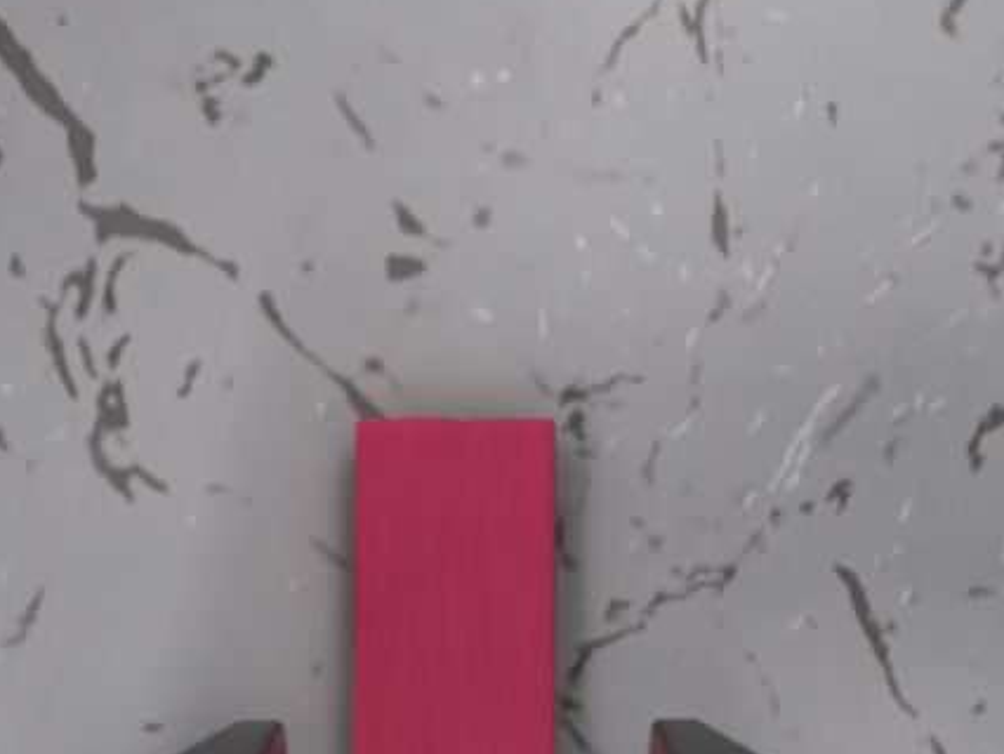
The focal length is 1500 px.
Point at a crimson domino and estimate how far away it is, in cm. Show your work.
Location: (465, 623)
Edges: (355, 643), (556, 643)
Apparent size = 556 - 355 = 201 px
Actual size ≈ 2.0 cm
Distance from the camera = focal length * actual size / apparent size = 1500 * 2.0 / 201 = 14.9 cm
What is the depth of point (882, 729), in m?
0.155
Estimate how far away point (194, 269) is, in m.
0.152
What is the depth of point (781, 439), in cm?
15.5
